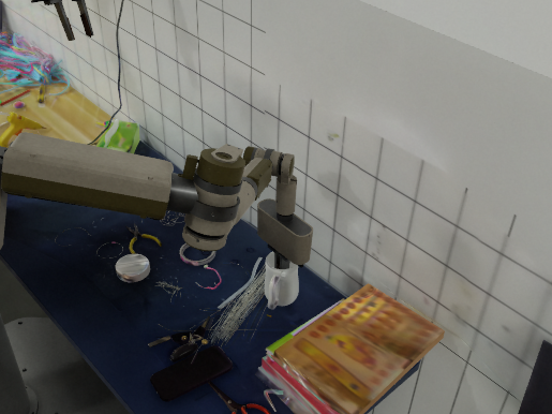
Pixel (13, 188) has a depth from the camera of 87cm.
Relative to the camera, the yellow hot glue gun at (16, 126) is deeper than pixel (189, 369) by 67cm.
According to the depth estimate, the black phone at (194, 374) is 132cm from the camera.
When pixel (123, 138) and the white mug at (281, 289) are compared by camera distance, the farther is pixel (123, 138).
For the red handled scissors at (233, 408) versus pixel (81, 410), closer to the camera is the red handled scissors at (233, 408).
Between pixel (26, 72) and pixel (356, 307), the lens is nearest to pixel (356, 307).
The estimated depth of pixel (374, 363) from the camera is 123cm.
